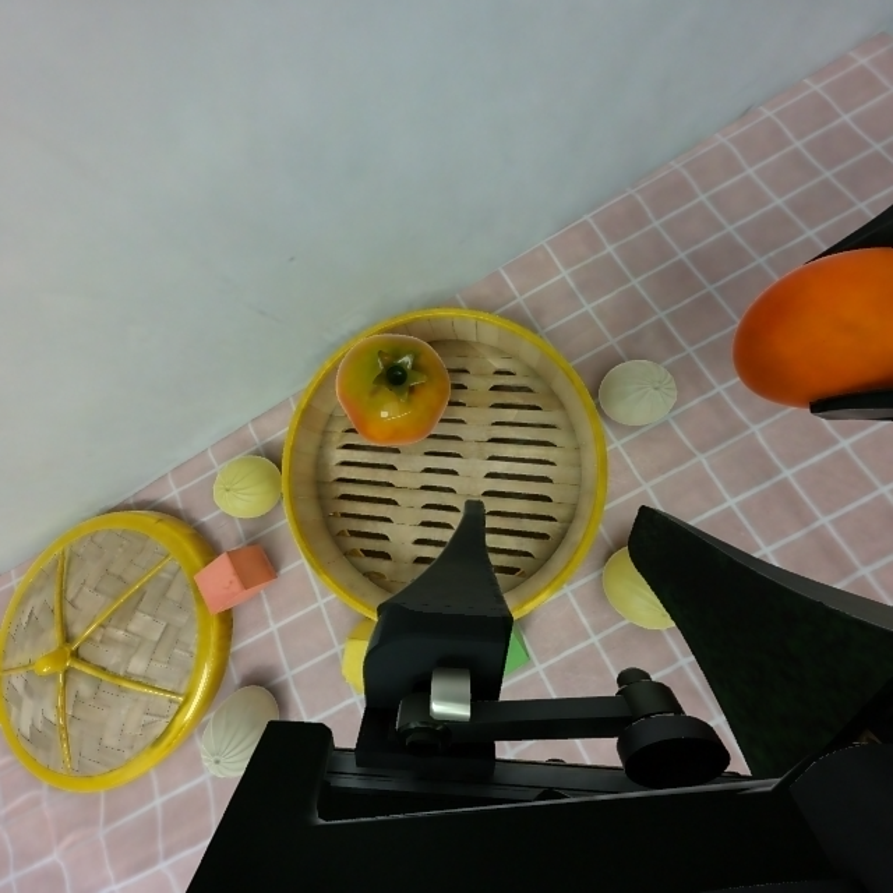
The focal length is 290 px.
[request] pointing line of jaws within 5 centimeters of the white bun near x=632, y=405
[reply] No.
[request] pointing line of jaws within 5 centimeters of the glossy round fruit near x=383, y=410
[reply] No.
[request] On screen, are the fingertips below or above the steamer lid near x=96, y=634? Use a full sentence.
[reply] In the picture, the fingertips are above the steamer lid near x=96, y=634.
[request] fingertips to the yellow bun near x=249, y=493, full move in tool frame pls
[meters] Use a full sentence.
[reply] Measured from the fingertips in the end effector's frame, the yellow bun near x=249, y=493 lies 0.211 meters to the left, 0.052 meters down and 0.101 meters forward.
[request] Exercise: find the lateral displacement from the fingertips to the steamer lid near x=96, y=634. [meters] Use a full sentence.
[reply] With respect to the gripper tips, the lateral displacement of the steamer lid near x=96, y=634 is 0.328 meters to the left.
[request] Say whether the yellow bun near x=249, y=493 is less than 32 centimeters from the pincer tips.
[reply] Yes.
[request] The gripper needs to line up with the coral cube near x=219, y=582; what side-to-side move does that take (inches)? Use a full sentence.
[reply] Lining my fingers up with the coral cube near x=219, y=582 takes a sideways move of 8.9 inches to the left.
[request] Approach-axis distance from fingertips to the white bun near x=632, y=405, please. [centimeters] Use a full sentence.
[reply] The fingertips would come level with the white bun near x=632, y=405 after a forward move of 11.3 centimeters.
